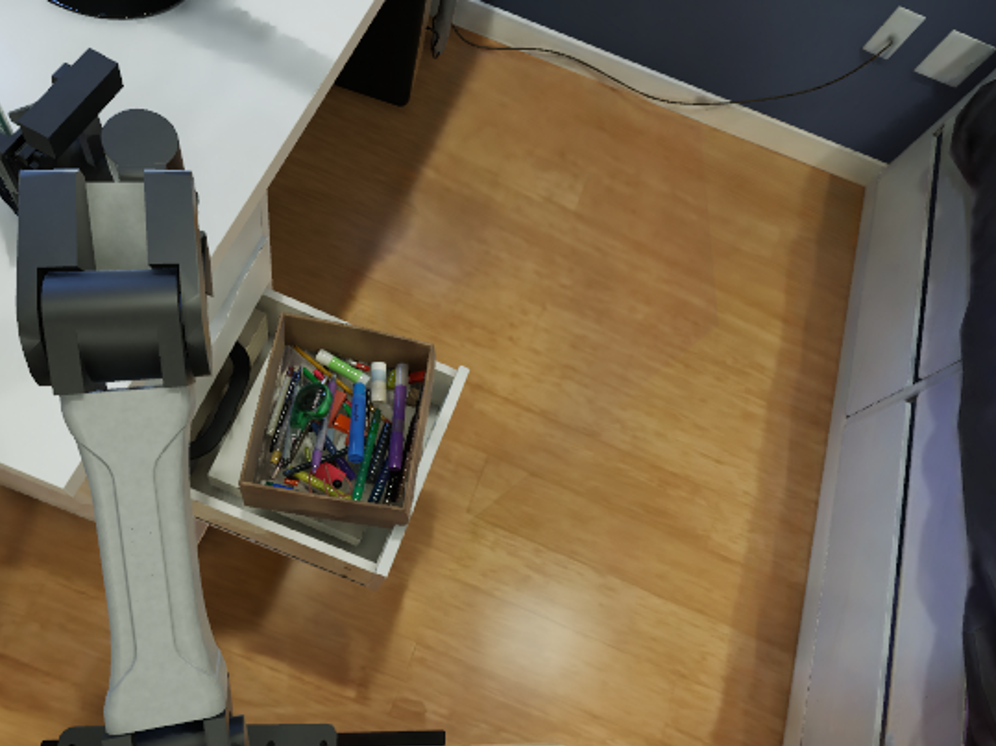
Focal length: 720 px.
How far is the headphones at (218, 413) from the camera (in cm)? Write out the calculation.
True size ≈ 16.8 cm
Endpoints: (199, 457), (246, 351)
Size in the image = √((246 - 199)² + (457 - 351)²) = 116 px
Distance from the camera = focal length · true size / size in the image = 720 · 16.8 / 116 = 104.3 cm
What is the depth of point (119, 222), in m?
0.43
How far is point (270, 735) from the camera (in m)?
0.56
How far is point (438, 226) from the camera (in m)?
1.69
